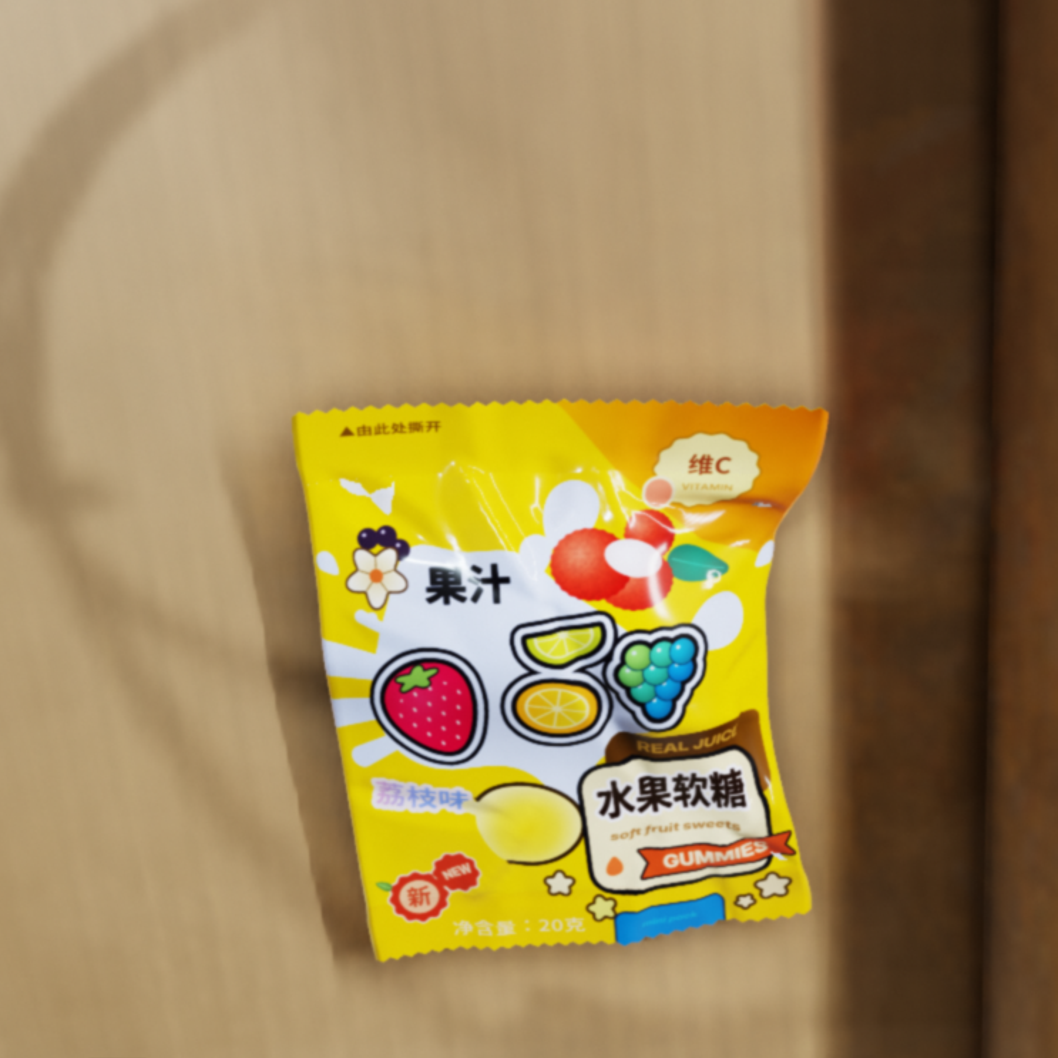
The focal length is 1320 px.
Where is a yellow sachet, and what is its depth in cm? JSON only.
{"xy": [544, 647], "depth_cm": 23.0}
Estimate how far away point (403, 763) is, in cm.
24.3
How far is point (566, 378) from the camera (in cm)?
23.9
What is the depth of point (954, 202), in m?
0.23
